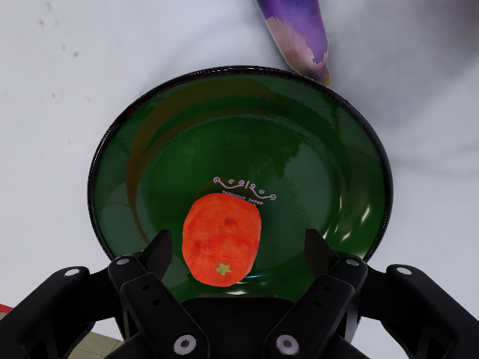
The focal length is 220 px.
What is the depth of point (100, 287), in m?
0.091
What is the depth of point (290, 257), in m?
0.221
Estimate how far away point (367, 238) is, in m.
0.181
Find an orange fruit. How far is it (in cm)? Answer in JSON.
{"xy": [215, 226], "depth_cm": 15.5}
